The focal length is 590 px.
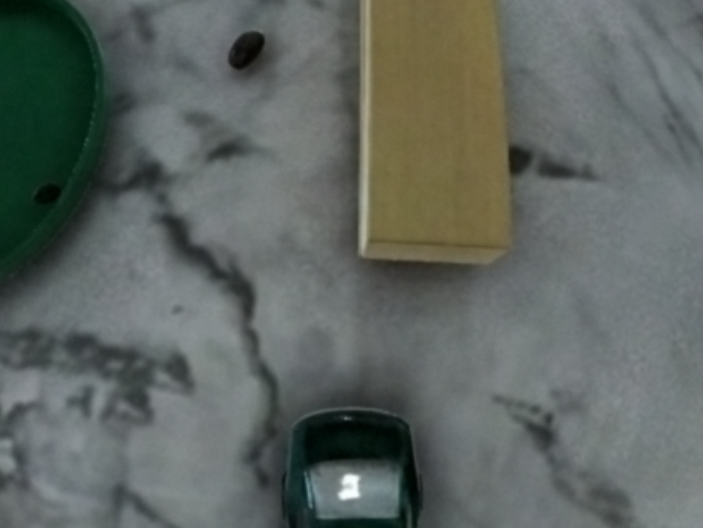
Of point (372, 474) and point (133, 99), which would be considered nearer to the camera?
point (372, 474)

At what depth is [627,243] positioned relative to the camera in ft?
0.437

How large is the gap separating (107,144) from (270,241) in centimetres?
4.7

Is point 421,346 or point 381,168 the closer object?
point 381,168

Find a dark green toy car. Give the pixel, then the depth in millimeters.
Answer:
(340, 509), 101 millimeters

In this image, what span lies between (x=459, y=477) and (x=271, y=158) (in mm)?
82

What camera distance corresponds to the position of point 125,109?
0.133 metres

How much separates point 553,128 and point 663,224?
36mm

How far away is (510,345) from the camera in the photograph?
0.127 m

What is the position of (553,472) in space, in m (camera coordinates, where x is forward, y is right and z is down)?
(0.122, 0.046, 0.046)

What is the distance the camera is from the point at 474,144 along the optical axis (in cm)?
10.3

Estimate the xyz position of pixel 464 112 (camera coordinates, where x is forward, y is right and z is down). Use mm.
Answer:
(104, 20, -27)

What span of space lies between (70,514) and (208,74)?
108 mm

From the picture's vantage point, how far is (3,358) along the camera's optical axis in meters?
0.121

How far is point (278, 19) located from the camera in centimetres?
13.9

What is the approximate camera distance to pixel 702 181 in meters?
0.138

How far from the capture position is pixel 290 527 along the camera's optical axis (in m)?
0.105
